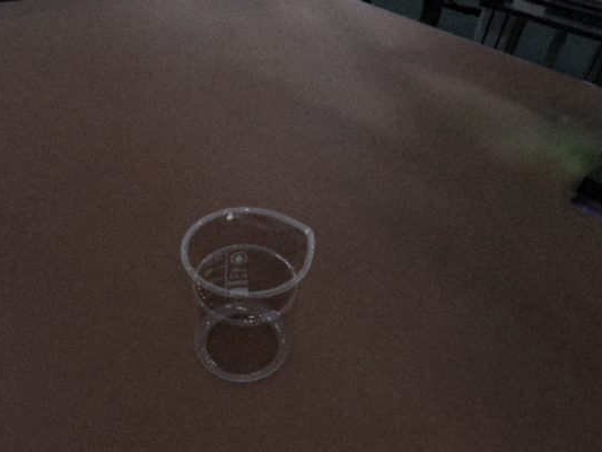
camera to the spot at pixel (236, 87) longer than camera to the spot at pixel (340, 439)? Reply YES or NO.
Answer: YES
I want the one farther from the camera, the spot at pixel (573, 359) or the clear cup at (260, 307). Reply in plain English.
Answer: The more distant is the spot at pixel (573, 359).
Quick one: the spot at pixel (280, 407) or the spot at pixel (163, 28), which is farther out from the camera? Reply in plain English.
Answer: The spot at pixel (163, 28) is further away.
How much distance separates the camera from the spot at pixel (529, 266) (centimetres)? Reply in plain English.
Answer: The spot at pixel (529, 266) sits about 27 cm away.
